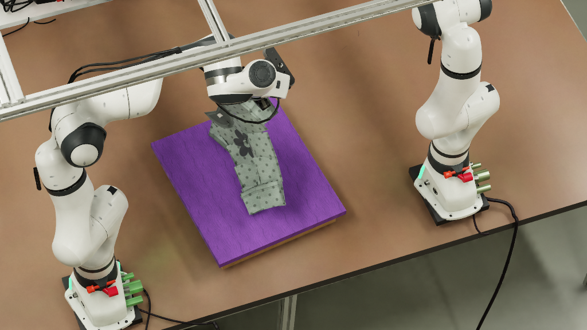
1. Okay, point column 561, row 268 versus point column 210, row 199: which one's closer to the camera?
point column 210, row 199
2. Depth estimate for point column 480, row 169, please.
roughly 4.70 metres
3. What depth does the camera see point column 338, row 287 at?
roughly 5.27 metres
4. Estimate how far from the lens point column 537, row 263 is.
roughly 5.36 metres
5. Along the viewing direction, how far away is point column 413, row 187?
roughly 4.65 metres
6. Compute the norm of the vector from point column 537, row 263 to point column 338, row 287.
roughly 0.70 metres
